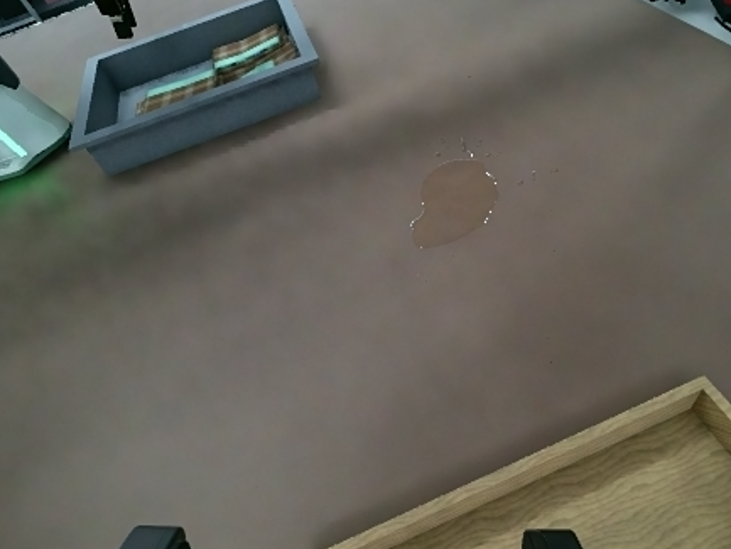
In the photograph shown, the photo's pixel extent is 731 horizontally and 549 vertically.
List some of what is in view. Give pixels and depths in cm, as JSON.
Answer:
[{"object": "tub", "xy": [167, 51], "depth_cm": 93.6}]

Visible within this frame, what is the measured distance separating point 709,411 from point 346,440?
0.928ft

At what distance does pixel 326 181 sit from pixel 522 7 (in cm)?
47.5

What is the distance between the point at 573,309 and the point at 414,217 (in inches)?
8.26

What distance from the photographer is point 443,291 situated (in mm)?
512

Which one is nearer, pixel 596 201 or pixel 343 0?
pixel 596 201

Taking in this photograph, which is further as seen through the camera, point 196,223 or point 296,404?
point 196,223

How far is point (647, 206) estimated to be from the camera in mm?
516

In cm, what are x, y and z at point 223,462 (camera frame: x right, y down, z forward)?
(-12.6, 16.7, 45.6)

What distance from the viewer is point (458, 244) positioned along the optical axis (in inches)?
21.50

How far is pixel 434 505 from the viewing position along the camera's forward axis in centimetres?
35.2

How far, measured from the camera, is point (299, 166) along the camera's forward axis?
70.0cm

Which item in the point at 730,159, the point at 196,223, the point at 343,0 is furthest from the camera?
the point at 343,0

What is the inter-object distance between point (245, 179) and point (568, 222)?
43.0 cm

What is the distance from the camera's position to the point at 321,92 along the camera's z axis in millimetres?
808

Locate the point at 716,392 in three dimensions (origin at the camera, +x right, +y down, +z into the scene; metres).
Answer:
(0.252, 0.085, 0.351)

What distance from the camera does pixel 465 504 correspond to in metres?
0.360

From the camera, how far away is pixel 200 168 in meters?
0.755
